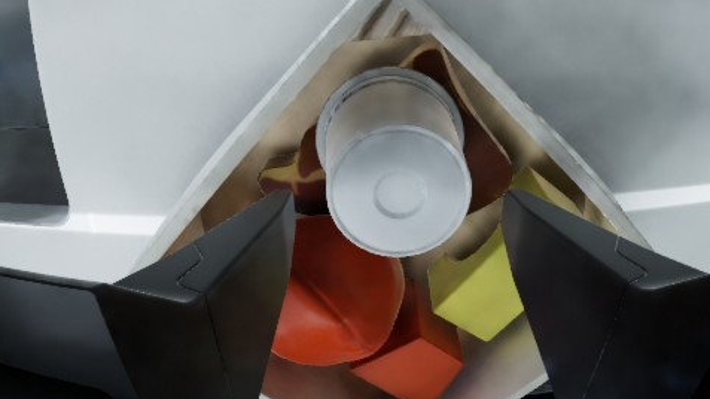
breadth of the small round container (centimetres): 3.5
